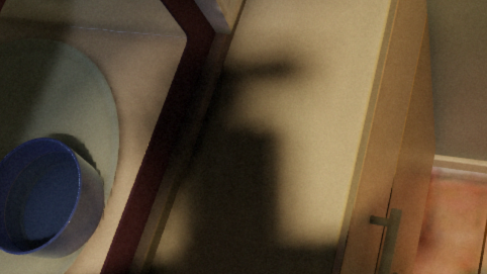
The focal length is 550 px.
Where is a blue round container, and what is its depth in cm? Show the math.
Location: (62, 196)
Opposite edges: (2, 250), (81, 157)
Size in pixels = √((81 - 2)² + (250 - 157)²) = 122 px
Real size ≈ 10.6 cm
Depth = focal length · real size / size in pixels = 550 · 10.6 / 122 = 47.8 cm
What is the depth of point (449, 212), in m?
1.315
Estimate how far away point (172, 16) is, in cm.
51.3
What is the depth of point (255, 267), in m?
0.502
